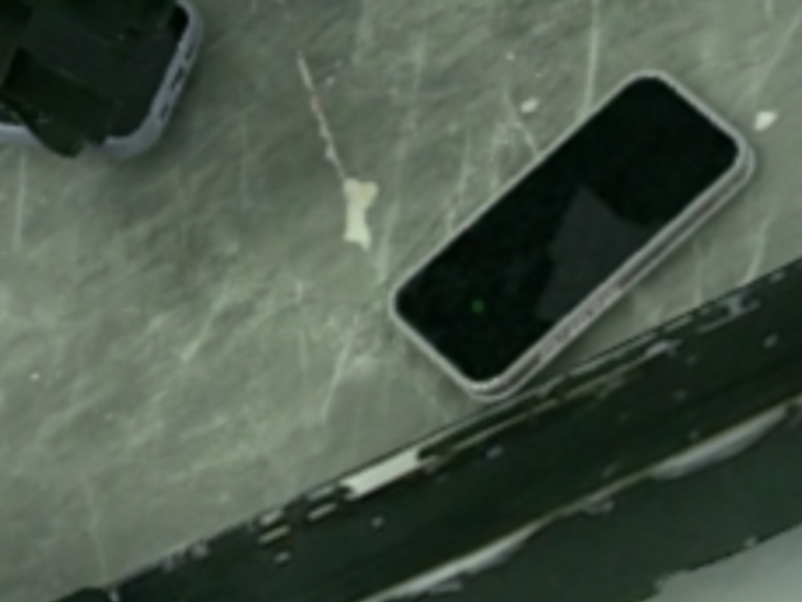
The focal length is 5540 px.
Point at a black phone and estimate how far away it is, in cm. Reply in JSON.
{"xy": [460, 316], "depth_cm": 222.4}
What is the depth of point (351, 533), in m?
2.195
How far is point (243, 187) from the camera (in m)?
2.322
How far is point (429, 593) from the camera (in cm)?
216.6
